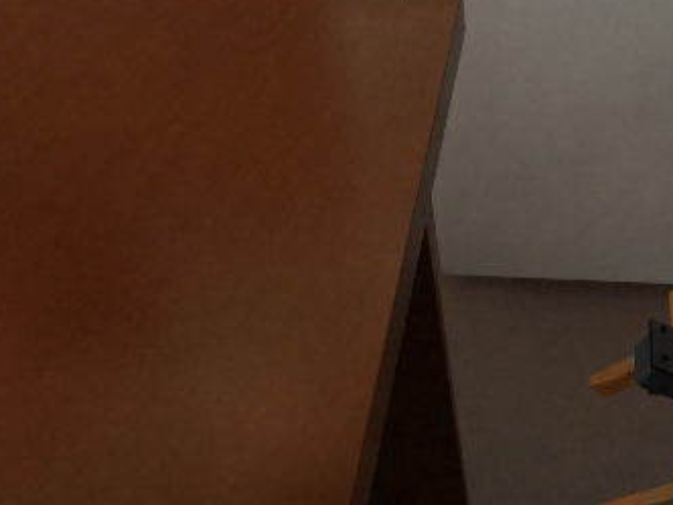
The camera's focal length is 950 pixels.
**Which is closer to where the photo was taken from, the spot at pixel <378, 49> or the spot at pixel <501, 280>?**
The spot at pixel <378, 49> is in front.

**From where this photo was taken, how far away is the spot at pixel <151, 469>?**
444 millimeters, roughly.

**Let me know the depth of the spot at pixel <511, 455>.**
It's 1259 millimeters away.

